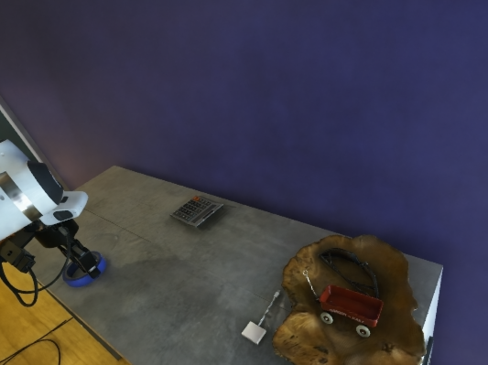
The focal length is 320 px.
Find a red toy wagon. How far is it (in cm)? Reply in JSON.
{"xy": [364, 310], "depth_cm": 53.6}
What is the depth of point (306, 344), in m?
0.52
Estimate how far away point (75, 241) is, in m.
0.69
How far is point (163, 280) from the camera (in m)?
0.73
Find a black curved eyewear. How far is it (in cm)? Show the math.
Pixel: (329, 255)
Opposite edges: (329, 248), (378, 290)
Apparent size = sqrt((378 - 329)^2 + (290 - 248)^2) = 65 px
Real size ≈ 11.7 cm
Distance from the camera = focal length * real size / apparent size = 320 * 11.7 / 65 = 57.6 cm
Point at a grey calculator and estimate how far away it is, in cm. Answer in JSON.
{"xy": [199, 206], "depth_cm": 91.5}
